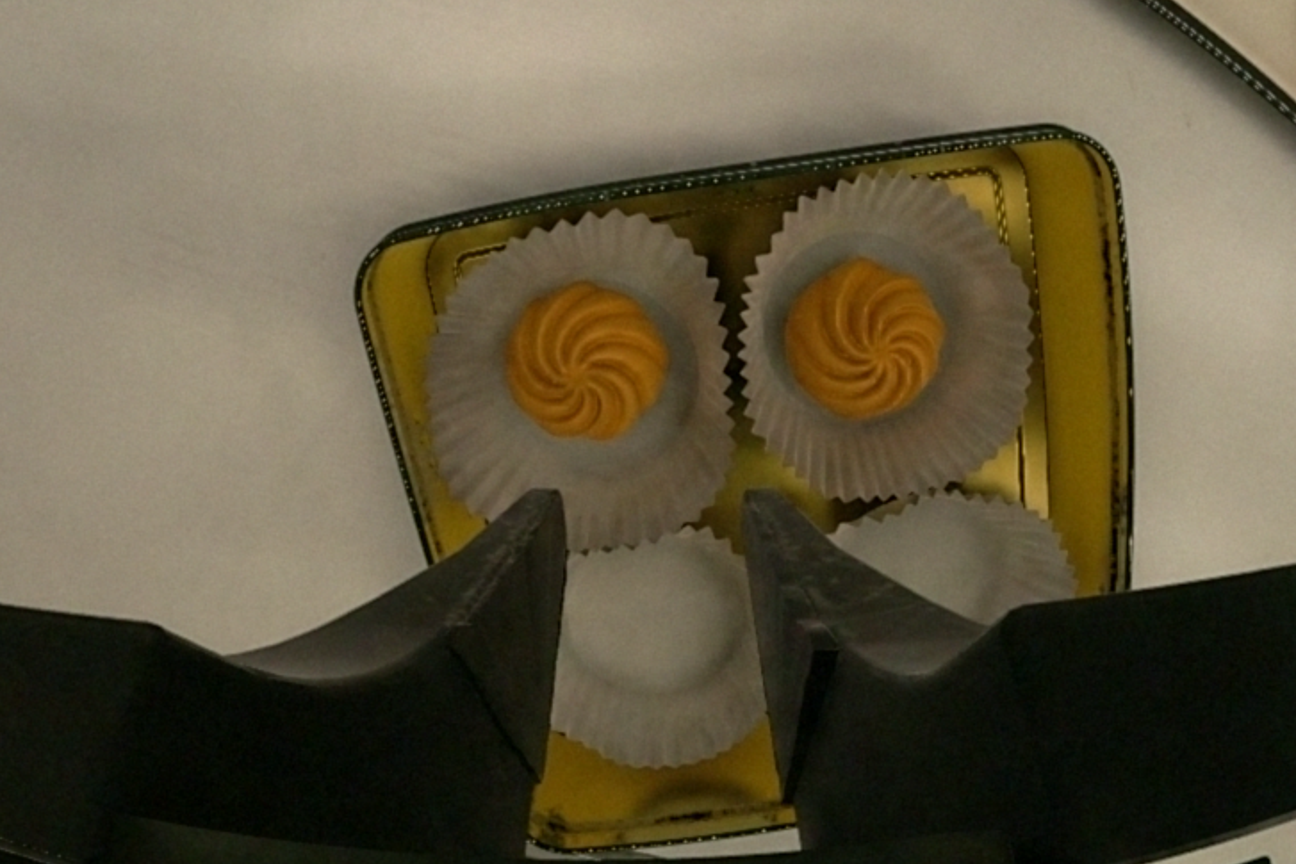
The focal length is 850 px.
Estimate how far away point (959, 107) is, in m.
0.216
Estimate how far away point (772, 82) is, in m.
0.215
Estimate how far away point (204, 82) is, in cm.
21.3
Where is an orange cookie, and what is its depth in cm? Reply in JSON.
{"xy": [869, 371], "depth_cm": 21.1}
